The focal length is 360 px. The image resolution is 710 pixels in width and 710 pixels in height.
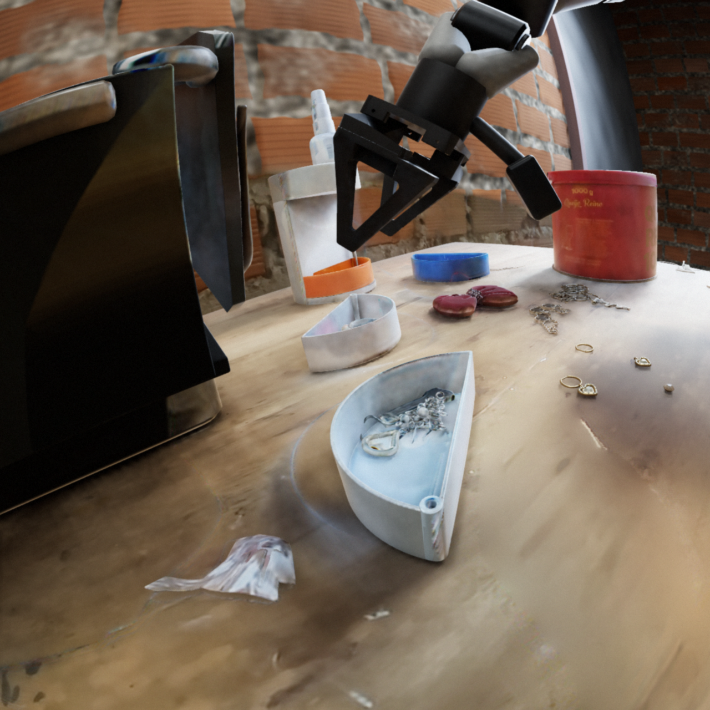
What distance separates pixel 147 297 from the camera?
2.59 inches

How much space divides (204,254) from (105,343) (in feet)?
0.15

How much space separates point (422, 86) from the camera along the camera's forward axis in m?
0.19

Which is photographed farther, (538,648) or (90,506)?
(90,506)

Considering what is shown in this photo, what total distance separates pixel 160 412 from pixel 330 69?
581 millimetres

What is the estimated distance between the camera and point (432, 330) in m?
0.27

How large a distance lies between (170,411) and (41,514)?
0.10 m

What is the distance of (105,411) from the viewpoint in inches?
2.98

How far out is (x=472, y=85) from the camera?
0.18m

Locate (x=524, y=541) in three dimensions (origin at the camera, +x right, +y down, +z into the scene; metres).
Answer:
(0.052, 0.057, 0.093)

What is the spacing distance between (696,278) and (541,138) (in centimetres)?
80.2

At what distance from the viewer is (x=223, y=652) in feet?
0.23

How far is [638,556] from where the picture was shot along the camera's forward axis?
0.07 meters

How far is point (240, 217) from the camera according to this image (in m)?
0.07

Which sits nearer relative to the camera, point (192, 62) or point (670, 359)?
point (192, 62)

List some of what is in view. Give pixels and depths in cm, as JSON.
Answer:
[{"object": "red tin can", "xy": [588, 241], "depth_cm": 31.1}, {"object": "dark red bow", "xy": [451, 304], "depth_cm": 27.7}, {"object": "white half round tray", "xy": [358, 340], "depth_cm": 22.3}]

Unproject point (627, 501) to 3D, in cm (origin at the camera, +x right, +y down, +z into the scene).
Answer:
(9.3, 5.0, 9.2)

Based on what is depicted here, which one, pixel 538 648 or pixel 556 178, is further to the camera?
pixel 556 178
